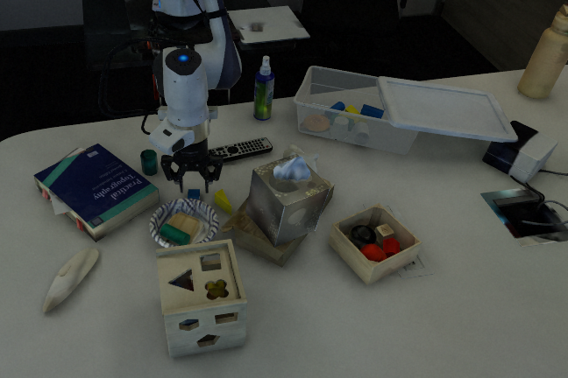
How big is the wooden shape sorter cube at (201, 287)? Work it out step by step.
True size ≈ 19.7 cm
Endpoints: (195, 243), (210, 350)
Size in the image = sqrt((210 - 195)^2 + (350 - 243)^2) = 108 px
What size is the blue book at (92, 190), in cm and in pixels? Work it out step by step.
True size ≈ 21.1 cm
Endpoints: (56, 215), (129, 166)
Size in the image = sqrt((129 - 56)^2 + (215 - 166)^2) = 88 px
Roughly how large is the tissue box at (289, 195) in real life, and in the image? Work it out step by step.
True size ≈ 16.7 cm
Endpoints: (255, 223), (316, 173)
Size in the image = sqrt((316 - 255)^2 + (223 - 173)^2) = 79 px
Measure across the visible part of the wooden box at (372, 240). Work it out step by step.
True size ≈ 14.6 cm
Endpoints: (350, 216), (398, 268)
Size in the image = sqrt((398 - 350)^2 + (268 - 216)^2) = 71 px
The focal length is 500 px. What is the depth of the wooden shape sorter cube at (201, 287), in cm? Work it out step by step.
Depth = focal length * true size / size in the image = 500 * 19.7 / 108 = 91.2 cm
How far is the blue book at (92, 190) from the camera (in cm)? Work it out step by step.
Depth = focal length * true size / size in the image = 500 * 21.1 / 88 = 119.9 cm
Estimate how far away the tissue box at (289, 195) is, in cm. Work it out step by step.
Depth = focal length * true size / size in the image = 500 * 16.7 / 79 = 105.7 cm
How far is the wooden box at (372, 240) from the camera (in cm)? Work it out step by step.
Depth = focal length * true size / size in the image = 500 * 14.6 / 71 = 102.8 cm
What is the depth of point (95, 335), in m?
0.940
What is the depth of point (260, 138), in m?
1.342
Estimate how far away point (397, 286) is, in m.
1.027
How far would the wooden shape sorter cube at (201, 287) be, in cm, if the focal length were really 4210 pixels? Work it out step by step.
Depth = focal length * true size / size in the image = 4210 * 19.7 / 108 = 767.9 cm
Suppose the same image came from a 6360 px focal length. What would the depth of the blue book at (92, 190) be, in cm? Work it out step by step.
Depth = focal length * true size / size in the image = 6360 * 21.1 / 88 = 1525.0 cm
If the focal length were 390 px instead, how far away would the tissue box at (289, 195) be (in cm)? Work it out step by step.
Depth = focal length * true size / size in the image = 390 * 16.7 / 79 = 82.4 cm
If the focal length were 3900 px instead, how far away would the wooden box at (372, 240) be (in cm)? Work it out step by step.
Depth = focal length * true size / size in the image = 3900 * 14.6 / 71 = 802.0 cm
